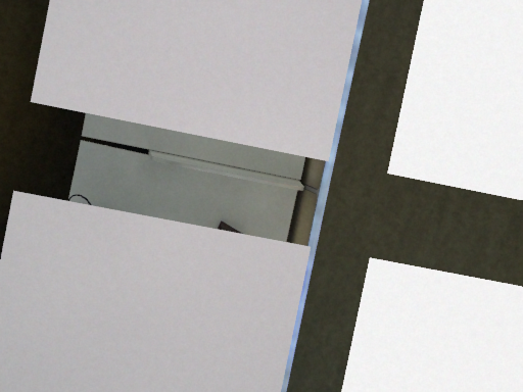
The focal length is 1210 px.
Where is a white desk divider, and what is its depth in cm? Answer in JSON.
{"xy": [259, 175], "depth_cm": 432.2}
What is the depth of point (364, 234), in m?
5.248
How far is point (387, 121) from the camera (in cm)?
521.6
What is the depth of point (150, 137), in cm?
433.7
